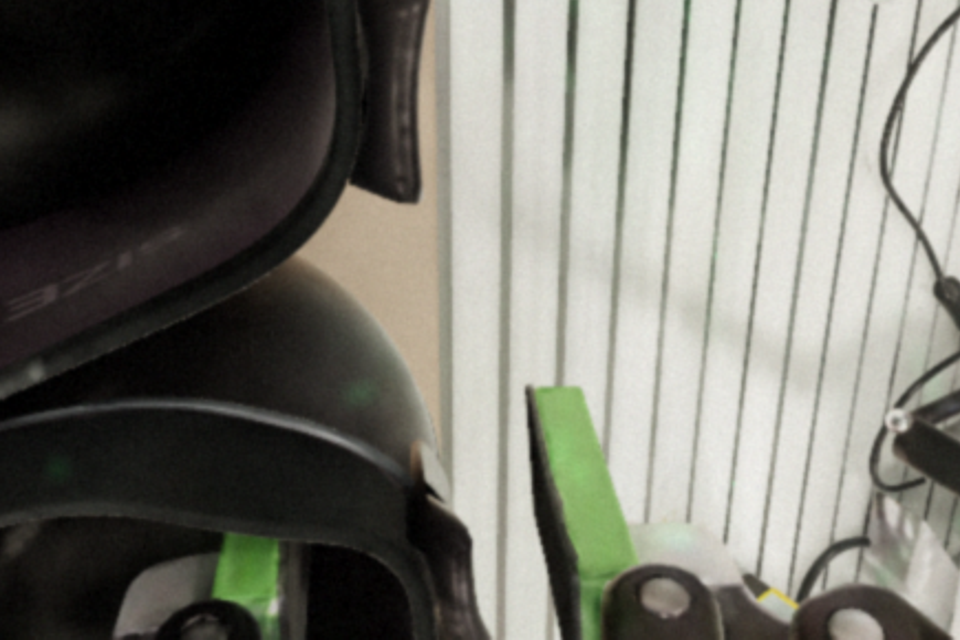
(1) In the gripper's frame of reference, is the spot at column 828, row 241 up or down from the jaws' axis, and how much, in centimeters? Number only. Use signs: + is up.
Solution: -13.6
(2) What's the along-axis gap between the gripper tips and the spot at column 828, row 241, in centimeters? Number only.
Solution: 33.9
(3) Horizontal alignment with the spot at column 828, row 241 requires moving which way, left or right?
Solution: right
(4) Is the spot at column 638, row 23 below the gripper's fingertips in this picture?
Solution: no
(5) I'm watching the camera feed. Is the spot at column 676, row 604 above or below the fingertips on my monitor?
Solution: below
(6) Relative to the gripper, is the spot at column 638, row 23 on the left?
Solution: no
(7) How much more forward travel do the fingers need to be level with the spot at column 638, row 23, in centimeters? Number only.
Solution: 28.4
